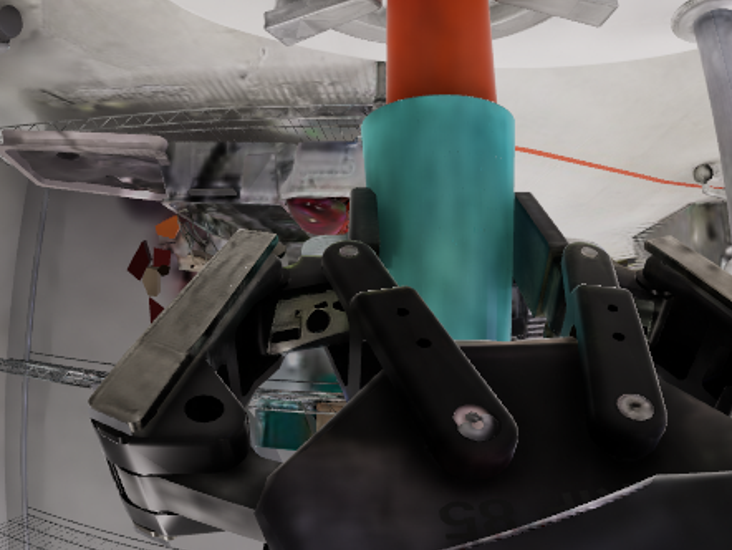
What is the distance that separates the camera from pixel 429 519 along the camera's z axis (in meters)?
0.068

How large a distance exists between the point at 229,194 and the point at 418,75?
1121mm

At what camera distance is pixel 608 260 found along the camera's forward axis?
124mm

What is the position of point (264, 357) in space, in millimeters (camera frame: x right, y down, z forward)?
(-23, 19, 125)

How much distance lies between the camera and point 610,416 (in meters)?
0.076

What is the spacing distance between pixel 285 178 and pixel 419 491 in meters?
1.244

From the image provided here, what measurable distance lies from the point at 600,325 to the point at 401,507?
0.050 m

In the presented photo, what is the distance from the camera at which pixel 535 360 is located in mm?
97

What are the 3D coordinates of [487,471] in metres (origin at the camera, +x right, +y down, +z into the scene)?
(0.016, 0.027, 0.072)

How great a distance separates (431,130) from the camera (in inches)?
5.76

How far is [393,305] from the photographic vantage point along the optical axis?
0.099 metres

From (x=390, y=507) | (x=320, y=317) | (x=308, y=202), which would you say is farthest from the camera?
(x=308, y=202)

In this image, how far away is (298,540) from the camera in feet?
0.216

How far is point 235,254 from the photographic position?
0.111 meters

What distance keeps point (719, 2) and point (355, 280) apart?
8.43 inches

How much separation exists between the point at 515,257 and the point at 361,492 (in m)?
0.106

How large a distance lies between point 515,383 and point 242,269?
55 mm

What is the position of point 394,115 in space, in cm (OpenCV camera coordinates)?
(0.8, -4.4, 15.1)

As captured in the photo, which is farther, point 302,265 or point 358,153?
point 358,153

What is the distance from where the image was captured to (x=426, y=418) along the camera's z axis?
0.078 m

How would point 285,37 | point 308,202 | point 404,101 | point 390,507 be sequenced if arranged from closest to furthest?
point 390,507
point 404,101
point 285,37
point 308,202

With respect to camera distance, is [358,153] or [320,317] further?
[358,153]

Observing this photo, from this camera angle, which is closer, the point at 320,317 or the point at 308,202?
the point at 320,317
